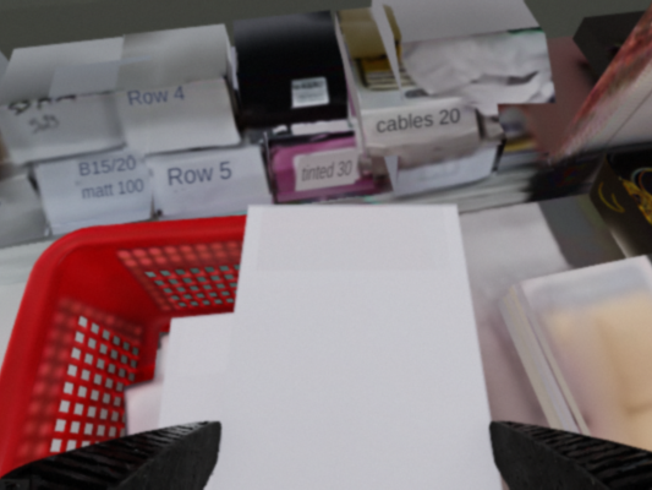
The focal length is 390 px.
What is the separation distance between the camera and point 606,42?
34.1 cm

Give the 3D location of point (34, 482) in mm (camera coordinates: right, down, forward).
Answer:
(-56, 46, 78)

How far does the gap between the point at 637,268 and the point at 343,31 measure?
0.265m

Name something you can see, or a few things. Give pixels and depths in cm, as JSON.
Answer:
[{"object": "red basket", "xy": [77, 281], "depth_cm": 19.6}]

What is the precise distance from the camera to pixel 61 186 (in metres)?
0.296

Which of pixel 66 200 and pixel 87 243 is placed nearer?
pixel 87 243

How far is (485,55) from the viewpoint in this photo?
0.266 meters

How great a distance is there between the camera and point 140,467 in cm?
8.2

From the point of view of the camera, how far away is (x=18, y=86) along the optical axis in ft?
0.985

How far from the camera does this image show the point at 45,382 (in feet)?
0.561

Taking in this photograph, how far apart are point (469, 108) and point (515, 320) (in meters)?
0.151

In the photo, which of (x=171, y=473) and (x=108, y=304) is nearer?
(x=171, y=473)

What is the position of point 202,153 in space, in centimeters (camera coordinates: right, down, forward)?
(-9.1, -6.7, 29.1)

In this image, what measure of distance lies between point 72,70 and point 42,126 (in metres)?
0.051

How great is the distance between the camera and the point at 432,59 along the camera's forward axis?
267mm

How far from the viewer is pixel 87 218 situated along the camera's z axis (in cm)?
29.8

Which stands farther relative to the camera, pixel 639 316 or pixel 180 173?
pixel 180 173

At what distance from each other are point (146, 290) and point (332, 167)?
0.506ft
